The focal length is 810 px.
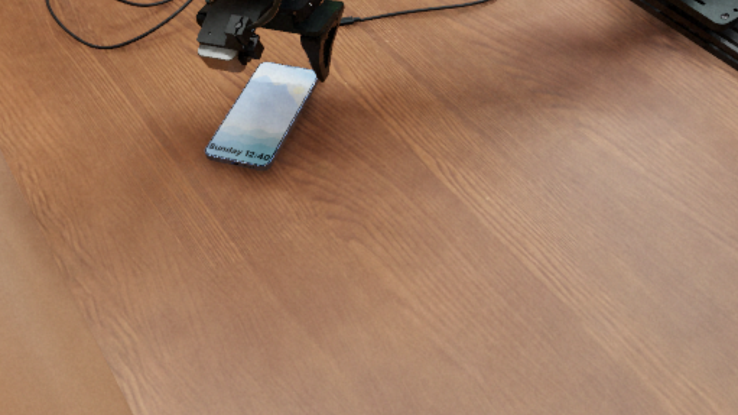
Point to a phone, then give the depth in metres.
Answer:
(259,116), 0.893 metres

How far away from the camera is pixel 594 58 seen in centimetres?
93.8

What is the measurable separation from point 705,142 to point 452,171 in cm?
26.5

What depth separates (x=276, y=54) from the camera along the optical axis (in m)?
0.977

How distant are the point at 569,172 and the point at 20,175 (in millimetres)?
574

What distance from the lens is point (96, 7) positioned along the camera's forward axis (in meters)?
1.060

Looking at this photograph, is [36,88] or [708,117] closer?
[708,117]

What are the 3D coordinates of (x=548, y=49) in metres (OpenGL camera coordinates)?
(0.210, 0.184, -0.953)

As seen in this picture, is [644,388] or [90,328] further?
[90,328]

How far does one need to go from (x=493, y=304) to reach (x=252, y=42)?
321mm

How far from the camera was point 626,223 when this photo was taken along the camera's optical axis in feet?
2.549

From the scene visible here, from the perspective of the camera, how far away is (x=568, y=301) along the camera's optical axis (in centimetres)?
72.3

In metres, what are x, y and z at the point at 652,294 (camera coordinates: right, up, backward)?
(0.253, -0.077, -0.723)

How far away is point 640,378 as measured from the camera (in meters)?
0.670

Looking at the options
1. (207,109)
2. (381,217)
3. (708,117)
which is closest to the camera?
(381,217)

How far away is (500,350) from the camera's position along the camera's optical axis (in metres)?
0.695

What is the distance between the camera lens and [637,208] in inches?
31.01

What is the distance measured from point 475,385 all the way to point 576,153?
0.291m
